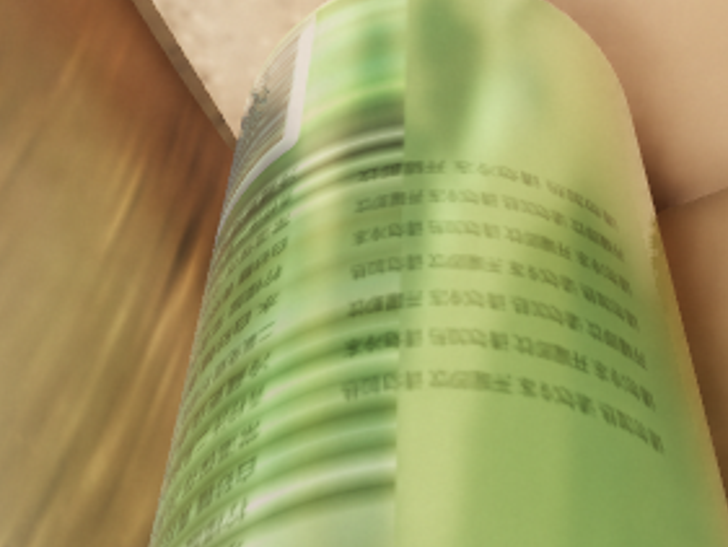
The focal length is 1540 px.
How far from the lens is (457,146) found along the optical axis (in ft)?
0.555

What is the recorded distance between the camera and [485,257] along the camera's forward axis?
15.0cm

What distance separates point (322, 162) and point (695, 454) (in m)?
0.056

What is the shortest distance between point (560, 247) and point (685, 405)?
20mm

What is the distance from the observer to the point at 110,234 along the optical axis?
0.732ft

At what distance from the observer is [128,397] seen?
0.213m

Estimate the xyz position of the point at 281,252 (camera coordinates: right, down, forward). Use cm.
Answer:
(-0.9, -0.2, 16.1)

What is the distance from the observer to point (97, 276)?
216mm

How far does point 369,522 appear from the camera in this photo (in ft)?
0.387

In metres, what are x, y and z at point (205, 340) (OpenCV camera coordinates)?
(-0.017, 0.007, 0.163)

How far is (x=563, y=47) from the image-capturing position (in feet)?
0.666

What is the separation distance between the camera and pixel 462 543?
0.115 metres

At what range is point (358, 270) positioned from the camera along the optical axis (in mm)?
150

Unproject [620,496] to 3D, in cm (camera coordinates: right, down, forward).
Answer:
(2.1, 1.8, 12.4)
